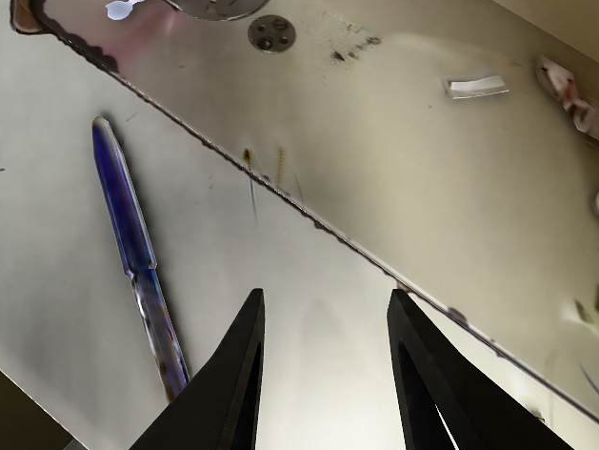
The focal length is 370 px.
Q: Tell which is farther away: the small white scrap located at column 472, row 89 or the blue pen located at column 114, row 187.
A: Comparing how far the small white scrap located at column 472, row 89 and the blue pen located at column 114, row 187 are from the camera, the farther is the small white scrap.
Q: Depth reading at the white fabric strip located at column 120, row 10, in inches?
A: The white fabric strip located at column 120, row 10 has a depth from the camera of 7.1 in.
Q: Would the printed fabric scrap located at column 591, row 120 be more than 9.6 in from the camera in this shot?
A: no
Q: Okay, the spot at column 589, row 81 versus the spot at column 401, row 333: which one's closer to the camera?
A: Out of the spot at column 589, row 81 and the spot at column 401, row 333, closest to the camera is the spot at column 401, row 333.
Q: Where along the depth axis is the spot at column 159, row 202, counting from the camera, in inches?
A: From the viewpoint of this photo, the spot at column 159, row 202 is 6.6 in away.
